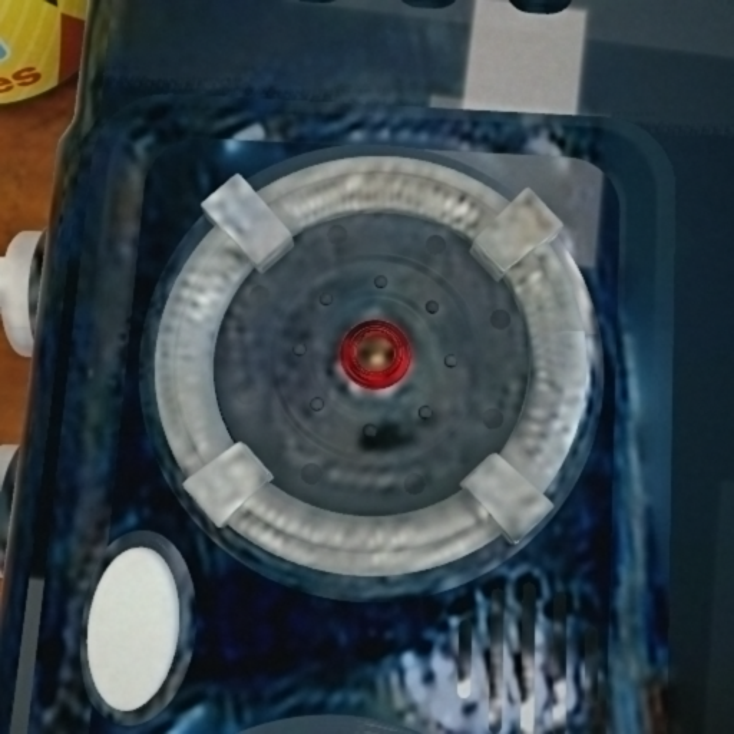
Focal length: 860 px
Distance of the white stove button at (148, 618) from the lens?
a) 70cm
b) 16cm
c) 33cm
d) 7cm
b) 16cm

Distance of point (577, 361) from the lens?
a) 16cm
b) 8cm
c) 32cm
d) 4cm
a) 16cm

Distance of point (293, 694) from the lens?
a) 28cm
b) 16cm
b) 16cm

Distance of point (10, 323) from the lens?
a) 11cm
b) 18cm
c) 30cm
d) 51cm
b) 18cm

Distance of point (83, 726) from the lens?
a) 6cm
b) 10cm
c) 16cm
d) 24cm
c) 16cm

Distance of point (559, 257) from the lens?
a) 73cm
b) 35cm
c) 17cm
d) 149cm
c) 17cm

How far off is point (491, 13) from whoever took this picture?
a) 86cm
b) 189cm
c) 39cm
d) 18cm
d) 18cm

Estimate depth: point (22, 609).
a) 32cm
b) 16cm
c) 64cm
b) 16cm

